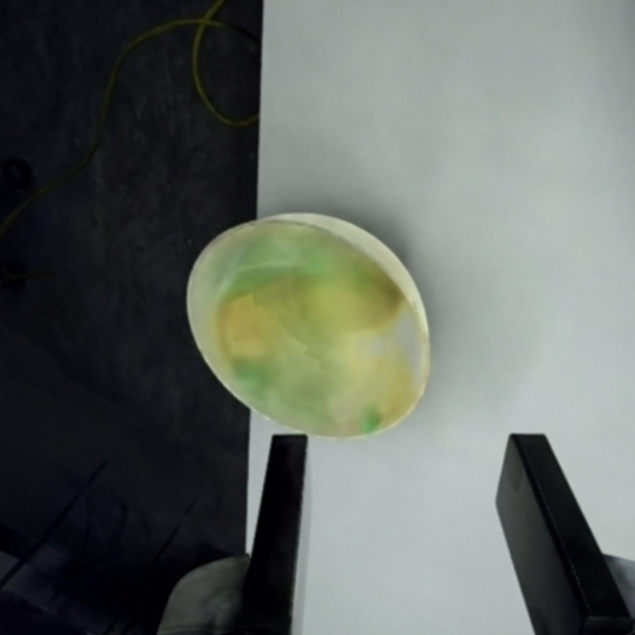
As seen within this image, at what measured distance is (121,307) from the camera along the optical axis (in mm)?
1449

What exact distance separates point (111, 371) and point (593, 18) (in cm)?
167.5

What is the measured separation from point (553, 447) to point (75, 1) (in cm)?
119.5

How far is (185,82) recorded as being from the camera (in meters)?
1.02

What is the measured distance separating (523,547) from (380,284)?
105mm

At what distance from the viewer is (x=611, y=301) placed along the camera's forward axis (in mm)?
155

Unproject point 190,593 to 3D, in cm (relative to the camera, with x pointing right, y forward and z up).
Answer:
(-1.9, 7.8, -4.0)

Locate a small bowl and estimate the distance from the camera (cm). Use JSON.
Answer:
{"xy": [304, 322], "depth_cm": 20.2}

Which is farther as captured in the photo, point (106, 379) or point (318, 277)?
point (106, 379)

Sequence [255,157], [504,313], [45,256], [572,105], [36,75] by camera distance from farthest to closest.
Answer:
[45,256] → [36,75] → [255,157] → [504,313] → [572,105]

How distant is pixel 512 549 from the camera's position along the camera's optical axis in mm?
99

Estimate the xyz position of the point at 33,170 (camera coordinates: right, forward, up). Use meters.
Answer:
(-0.695, 1.301, 0.361)

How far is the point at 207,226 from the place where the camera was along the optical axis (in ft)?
3.89

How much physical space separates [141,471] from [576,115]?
6.476 feet

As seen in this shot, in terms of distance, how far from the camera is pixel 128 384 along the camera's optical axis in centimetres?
163.0

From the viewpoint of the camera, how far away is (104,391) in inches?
66.98

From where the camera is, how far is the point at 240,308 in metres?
0.19

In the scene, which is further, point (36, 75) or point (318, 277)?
point (36, 75)
